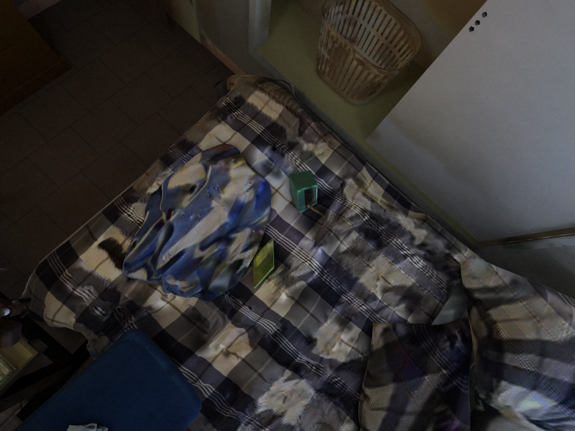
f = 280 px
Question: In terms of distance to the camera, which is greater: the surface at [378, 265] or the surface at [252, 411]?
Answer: surface at [378, 265]

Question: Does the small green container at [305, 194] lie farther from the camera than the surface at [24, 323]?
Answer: No.

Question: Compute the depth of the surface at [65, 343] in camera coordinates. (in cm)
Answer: 159.9

